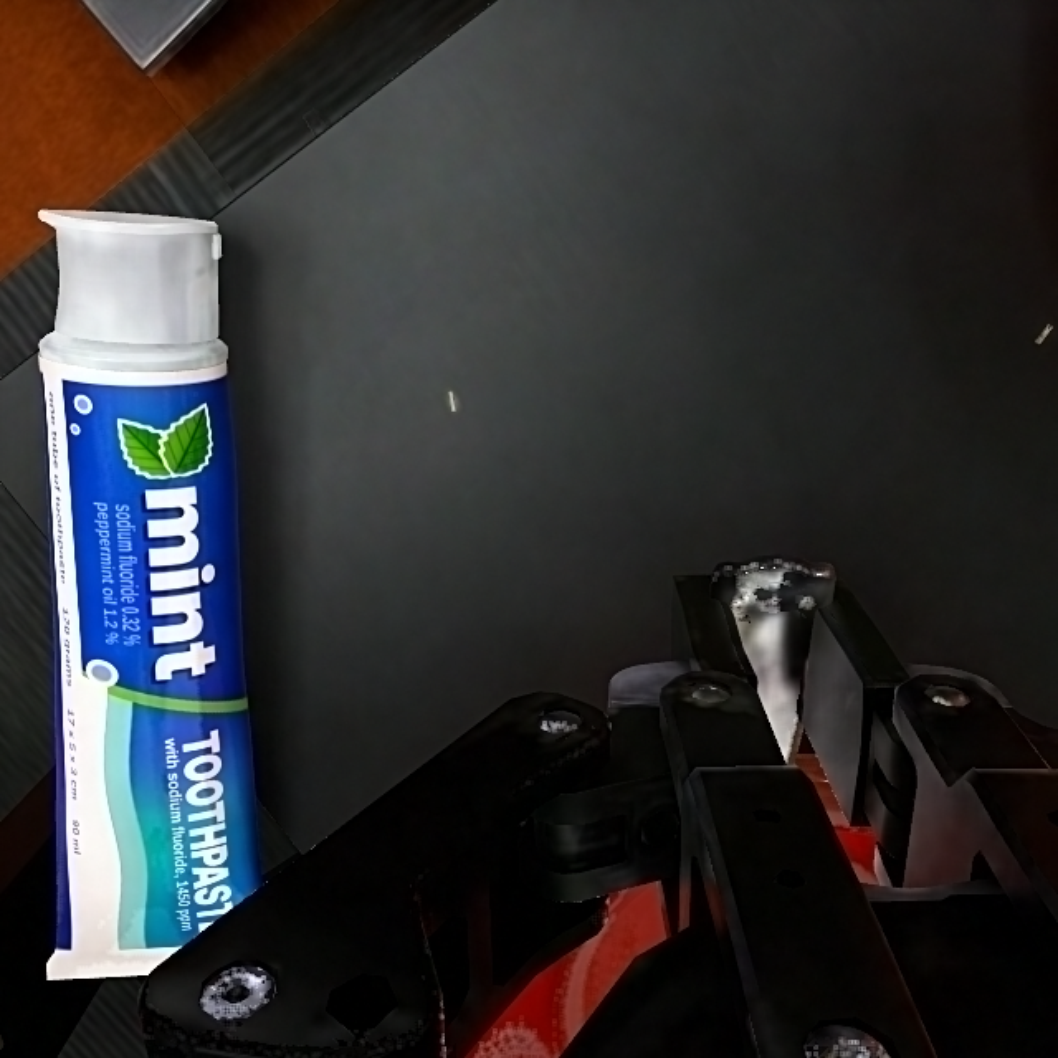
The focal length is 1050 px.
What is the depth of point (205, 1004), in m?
0.081
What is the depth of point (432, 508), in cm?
23.1
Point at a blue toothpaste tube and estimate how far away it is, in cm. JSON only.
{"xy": [157, 647], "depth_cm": 20.7}
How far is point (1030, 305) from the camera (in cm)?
21.6
